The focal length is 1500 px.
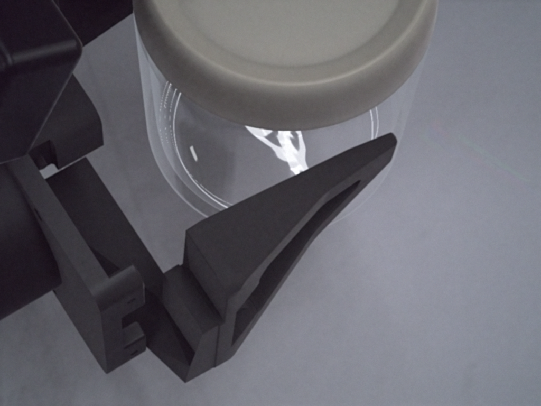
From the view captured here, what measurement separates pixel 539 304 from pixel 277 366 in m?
0.09

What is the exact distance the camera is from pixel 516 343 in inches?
19.90

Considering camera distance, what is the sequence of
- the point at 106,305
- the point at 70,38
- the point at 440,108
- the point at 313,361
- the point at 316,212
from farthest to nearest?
1. the point at 440,108
2. the point at 313,361
3. the point at 316,212
4. the point at 106,305
5. the point at 70,38

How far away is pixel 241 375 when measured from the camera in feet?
1.64

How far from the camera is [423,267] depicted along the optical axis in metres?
0.51

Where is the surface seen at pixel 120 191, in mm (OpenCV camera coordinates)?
(-52, -4, 521)

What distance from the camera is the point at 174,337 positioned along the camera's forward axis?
42.4cm

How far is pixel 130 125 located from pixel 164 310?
0.12 meters

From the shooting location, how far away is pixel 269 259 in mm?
394

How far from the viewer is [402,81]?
0.40m

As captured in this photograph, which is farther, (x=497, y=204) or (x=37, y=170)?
(x=497, y=204)

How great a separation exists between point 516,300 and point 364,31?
0.15m

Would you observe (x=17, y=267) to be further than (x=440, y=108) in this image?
No

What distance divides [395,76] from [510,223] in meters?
0.14

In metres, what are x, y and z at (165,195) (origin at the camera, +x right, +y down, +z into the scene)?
(-0.037, -0.002, 0.521)

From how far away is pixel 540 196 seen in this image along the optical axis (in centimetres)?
52.5

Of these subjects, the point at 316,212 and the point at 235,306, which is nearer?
the point at 235,306

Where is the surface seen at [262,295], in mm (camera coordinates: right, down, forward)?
(-2, 27, 432)

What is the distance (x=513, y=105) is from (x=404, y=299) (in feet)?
0.28

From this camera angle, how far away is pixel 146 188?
52.1 cm

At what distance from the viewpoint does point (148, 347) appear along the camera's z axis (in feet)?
1.43

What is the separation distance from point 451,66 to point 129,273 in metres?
0.20

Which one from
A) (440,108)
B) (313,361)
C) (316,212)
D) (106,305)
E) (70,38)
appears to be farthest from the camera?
(440,108)
